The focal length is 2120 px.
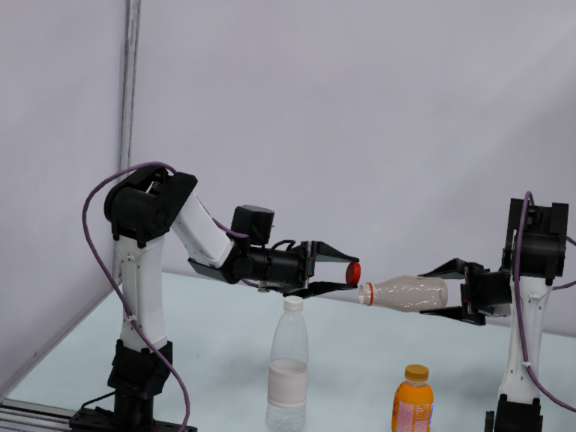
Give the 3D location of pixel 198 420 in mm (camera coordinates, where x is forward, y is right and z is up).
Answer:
(3532, -149, -340)

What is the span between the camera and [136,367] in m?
3.373

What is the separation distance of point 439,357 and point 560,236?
679mm

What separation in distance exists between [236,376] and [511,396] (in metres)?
0.644

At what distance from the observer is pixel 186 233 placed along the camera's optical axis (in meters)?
3.390

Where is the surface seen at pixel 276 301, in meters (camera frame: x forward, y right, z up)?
(4.095, -0.022, -0.166)

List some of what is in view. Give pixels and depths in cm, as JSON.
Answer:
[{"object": "translucent bottle", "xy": [421, 292], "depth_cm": 359.8}, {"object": "red bottle cap", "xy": [353, 269], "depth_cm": 358.0}, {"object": "orange bottle cap", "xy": [417, 375], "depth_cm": 348.0}]

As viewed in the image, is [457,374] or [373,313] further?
[373,313]

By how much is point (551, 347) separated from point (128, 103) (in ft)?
3.055

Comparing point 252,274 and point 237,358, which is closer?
point 252,274

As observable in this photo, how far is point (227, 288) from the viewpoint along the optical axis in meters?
4.147

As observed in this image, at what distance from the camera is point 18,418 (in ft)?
11.443

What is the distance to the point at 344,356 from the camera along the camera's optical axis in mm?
3851

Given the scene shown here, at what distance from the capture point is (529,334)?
3.248 meters

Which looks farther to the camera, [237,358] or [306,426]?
[237,358]

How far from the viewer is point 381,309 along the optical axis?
4098mm

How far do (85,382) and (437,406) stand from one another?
1.997 feet

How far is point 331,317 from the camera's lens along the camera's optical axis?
13.240ft
